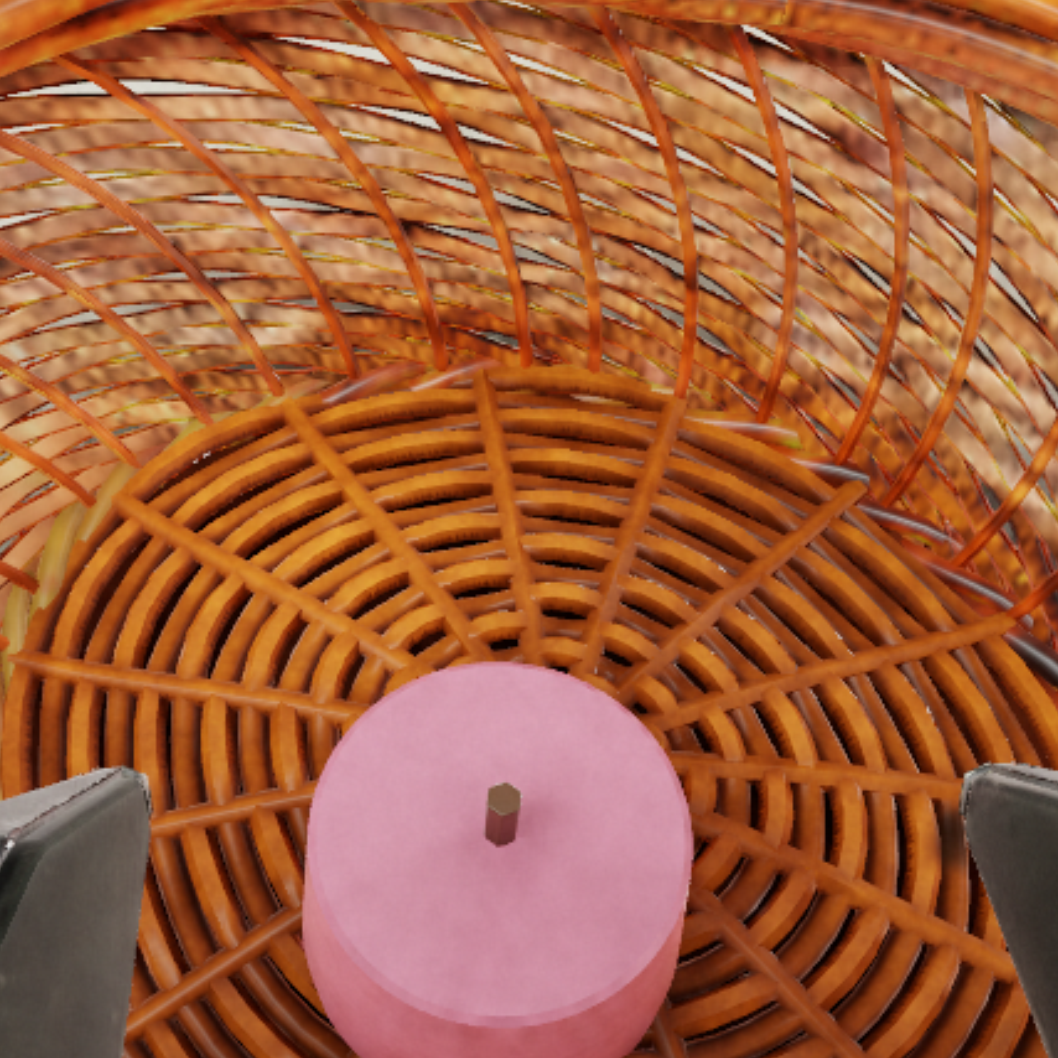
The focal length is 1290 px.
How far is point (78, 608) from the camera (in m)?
0.220
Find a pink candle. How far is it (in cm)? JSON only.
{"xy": [437, 868], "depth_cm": 15.9}
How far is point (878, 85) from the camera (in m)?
0.197
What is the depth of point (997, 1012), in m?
0.193
